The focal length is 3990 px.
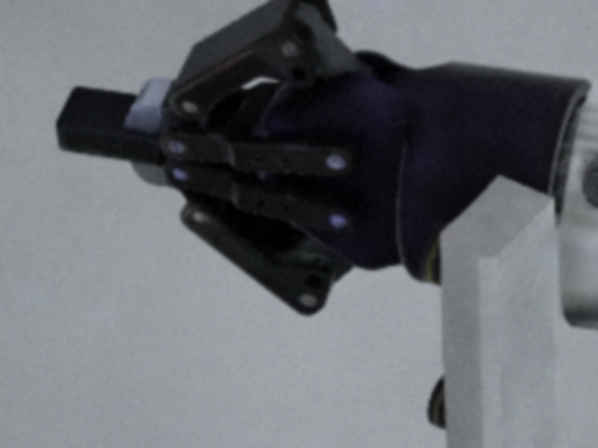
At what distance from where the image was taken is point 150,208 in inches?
70.95

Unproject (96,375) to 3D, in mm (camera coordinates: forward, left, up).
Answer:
(1877, 95, -71)

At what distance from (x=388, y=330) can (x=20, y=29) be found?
0.781 feet

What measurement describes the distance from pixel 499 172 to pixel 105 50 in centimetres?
48.4

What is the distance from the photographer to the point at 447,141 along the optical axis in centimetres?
128.9

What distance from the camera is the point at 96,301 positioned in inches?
72.59

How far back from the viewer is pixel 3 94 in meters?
1.760

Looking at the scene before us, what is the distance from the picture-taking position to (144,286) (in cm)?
183.6

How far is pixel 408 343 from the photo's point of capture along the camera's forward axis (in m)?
1.851

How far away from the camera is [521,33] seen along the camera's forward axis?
1720 mm

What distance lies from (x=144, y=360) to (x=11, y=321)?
0.065 meters

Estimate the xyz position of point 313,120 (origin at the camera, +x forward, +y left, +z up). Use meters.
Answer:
(1.312, -0.005, 0.034)

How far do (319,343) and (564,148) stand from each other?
578 mm

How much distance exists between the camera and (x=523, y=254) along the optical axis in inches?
48.04

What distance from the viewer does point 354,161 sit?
1.312m

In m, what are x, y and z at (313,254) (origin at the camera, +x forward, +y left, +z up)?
(1.358, -0.005, -0.010)

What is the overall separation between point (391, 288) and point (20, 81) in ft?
0.664
